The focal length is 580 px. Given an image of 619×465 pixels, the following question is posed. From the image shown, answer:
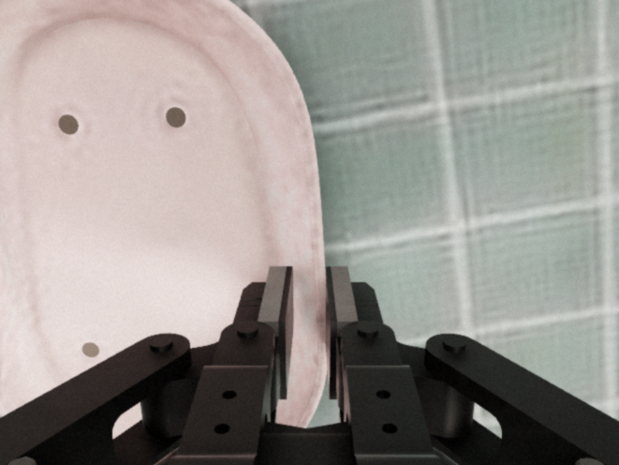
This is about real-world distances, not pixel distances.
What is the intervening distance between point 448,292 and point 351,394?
3.96 inches

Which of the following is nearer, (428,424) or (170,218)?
(428,424)

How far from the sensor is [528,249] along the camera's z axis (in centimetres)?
18.7

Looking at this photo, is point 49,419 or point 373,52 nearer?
point 49,419

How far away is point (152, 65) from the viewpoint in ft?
0.537

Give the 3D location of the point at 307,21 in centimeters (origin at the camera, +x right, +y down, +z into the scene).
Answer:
(-0.1, -5.9, 16.4)

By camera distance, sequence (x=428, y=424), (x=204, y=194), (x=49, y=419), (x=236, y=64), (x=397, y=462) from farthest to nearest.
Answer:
(x=204, y=194), (x=236, y=64), (x=428, y=424), (x=49, y=419), (x=397, y=462)

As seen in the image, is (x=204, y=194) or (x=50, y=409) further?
(x=204, y=194)

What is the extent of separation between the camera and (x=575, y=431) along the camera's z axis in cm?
9.8

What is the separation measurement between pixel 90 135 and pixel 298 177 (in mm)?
64

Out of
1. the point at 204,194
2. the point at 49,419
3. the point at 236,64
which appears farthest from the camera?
the point at 204,194

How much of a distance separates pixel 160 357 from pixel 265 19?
0.098 meters

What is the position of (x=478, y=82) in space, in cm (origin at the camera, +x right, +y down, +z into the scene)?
(4.9, -4.4, 16.9)

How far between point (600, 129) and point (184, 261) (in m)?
0.133

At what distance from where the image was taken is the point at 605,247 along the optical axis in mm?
186

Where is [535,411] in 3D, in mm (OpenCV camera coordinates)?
(40, 32, 103)

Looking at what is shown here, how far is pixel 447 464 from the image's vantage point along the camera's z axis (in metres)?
0.092

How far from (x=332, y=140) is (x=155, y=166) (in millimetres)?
54

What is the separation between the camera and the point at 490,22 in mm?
164

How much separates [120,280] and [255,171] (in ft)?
0.190

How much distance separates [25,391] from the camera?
189 millimetres

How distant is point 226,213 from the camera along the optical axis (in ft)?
0.584

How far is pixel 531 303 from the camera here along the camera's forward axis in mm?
193
